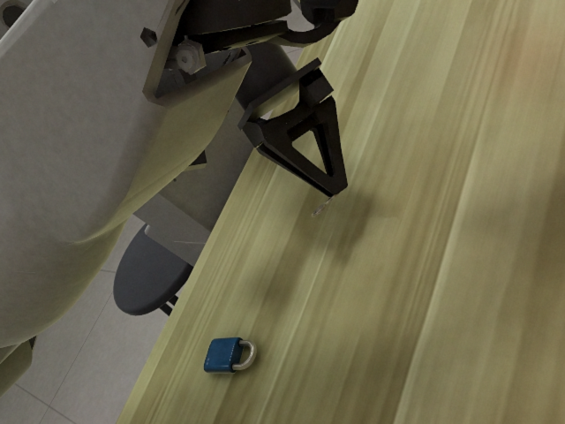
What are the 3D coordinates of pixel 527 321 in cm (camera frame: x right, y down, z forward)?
(16.5, 7.3, 36.8)

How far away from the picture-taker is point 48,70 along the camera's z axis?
23.4 centimetres

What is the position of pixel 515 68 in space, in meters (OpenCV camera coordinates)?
(0.215, -0.132, 0.506)

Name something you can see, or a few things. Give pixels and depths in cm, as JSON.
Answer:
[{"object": "blue padlock", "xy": [222, 360], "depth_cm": 52.1}]

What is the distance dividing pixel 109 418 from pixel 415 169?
1.72 meters

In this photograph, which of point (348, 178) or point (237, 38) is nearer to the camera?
point (237, 38)

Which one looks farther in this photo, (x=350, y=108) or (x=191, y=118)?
(x=350, y=108)

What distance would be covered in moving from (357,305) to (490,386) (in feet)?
0.45

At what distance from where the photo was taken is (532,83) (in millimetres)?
482

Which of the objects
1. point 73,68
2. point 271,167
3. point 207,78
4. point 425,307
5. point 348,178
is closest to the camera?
point 73,68

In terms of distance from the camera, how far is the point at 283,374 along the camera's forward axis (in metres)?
0.48

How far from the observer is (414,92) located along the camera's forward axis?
1.909 feet

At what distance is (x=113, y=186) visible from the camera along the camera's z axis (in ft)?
0.82

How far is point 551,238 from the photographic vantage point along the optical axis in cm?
39.0

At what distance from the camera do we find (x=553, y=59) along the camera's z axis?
48.1 cm

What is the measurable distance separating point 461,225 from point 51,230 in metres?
0.31

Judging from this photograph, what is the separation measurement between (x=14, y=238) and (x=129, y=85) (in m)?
0.14

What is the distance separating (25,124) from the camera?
25.5cm
